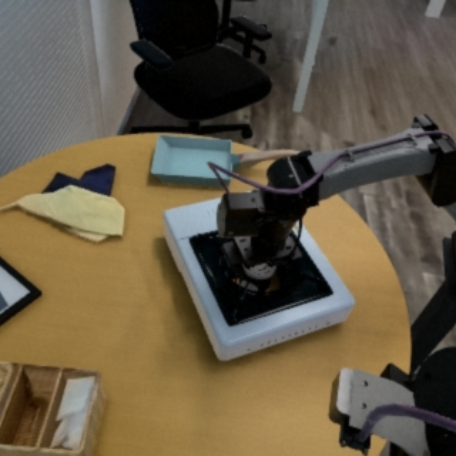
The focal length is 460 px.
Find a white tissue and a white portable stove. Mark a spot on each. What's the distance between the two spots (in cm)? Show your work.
White tissue: at (71, 438), depth ~ 67.0 cm
White portable stove: at (197, 213), depth ~ 98.6 cm
Gap across the image ~ 37.6 cm
Depth gap = 98.6 - 67.0 = 31.6 cm
Total distance = sqrt(gap across the image**2 + depth gap**2) = sqrt(37.6**2 + 31.6**2) = 49.1 cm
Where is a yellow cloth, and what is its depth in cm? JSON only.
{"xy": [57, 207], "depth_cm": 105.9}
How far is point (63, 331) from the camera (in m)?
0.867
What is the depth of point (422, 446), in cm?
36.9
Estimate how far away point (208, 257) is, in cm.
91.0
